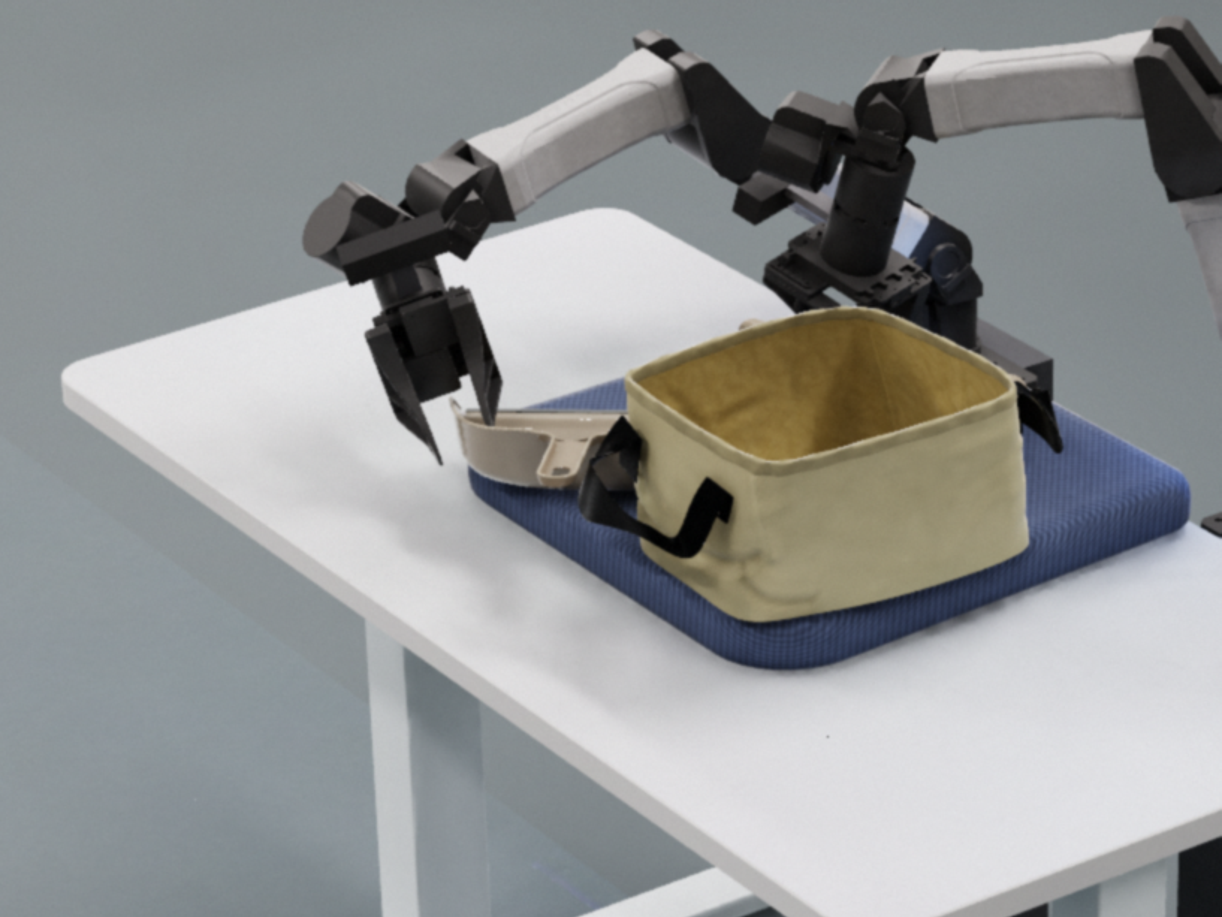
Let me know the length of the beige fabric basket. (in meters)
=> 0.39
